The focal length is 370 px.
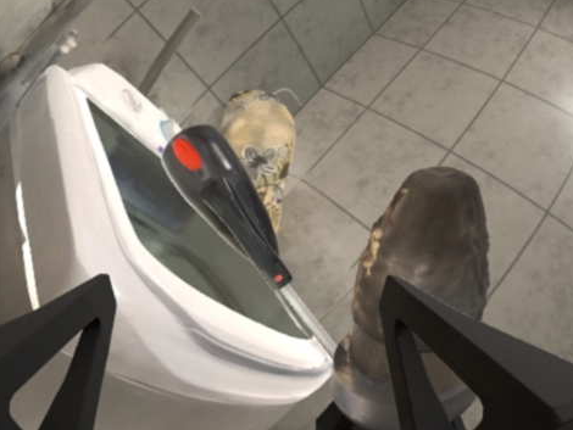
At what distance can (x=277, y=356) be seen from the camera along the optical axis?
0.394 metres

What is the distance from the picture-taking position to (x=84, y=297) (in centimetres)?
8.9

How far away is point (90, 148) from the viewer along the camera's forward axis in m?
0.372

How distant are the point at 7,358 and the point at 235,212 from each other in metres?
0.479

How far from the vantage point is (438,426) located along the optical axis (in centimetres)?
8.9

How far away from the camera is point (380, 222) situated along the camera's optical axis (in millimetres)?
196

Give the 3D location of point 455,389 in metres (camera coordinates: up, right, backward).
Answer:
(-0.097, 0.097, -0.181)

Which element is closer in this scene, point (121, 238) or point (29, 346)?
point (29, 346)

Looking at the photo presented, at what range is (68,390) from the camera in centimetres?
8.5

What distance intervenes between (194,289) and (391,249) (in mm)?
218

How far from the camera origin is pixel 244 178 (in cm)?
56.1

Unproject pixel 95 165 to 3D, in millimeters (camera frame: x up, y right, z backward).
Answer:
(53, -197, -350)

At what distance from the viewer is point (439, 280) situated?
0.167 metres

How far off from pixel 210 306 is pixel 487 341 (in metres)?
0.296

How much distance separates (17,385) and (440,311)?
0.317 feet

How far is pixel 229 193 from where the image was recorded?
53.0 centimetres

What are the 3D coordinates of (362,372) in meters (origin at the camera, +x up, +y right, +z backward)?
(-0.090, 0.045, -0.200)

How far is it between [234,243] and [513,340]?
1.735ft

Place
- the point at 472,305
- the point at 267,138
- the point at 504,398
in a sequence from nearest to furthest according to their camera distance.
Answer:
the point at 504,398, the point at 472,305, the point at 267,138

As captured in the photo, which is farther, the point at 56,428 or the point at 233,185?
the point at 233,185

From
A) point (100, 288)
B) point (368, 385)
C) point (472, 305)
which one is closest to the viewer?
point (100, 288)

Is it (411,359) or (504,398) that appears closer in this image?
(504,398)

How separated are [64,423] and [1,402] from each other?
0.122 ft
